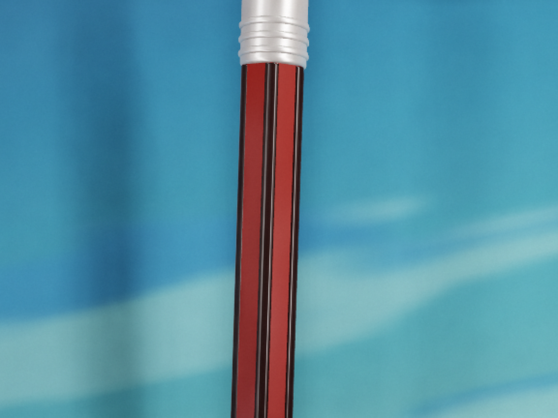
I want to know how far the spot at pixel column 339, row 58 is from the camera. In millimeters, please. Around 100 mm.
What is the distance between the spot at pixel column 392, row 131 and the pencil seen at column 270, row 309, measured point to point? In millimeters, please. Just about 39 mm.
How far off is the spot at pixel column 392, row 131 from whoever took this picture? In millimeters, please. Close to 99 mm.
